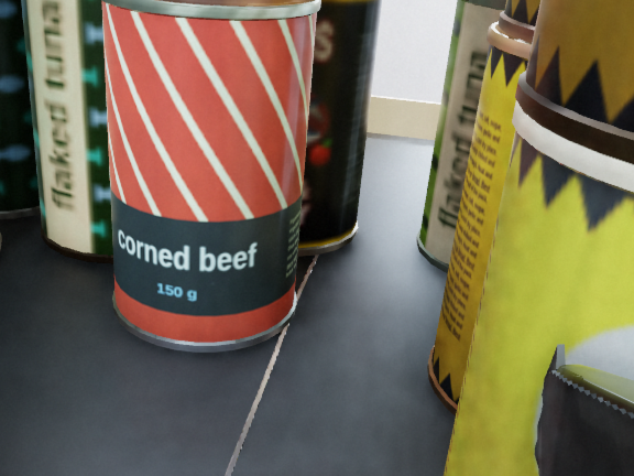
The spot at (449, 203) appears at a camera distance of 9.2 inches.
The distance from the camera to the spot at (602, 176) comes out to 3.0 inches.
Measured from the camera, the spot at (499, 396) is 3.9 inches away.
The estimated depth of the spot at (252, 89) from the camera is 6.4 inches.
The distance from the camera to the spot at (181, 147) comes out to 6.5 inches.
